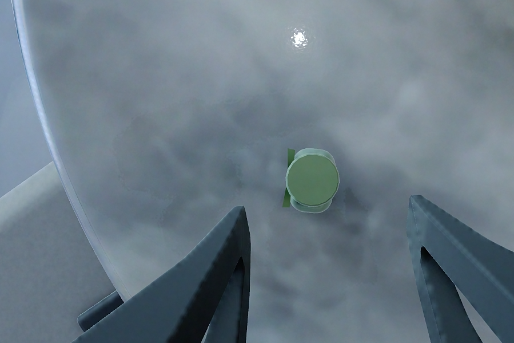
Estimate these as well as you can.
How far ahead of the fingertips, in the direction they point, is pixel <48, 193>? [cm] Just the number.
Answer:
18.9
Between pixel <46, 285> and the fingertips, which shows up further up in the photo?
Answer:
the fingertips
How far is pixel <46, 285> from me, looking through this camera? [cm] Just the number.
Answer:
35.5
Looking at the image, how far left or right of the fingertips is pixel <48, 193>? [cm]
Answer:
left by 22.3
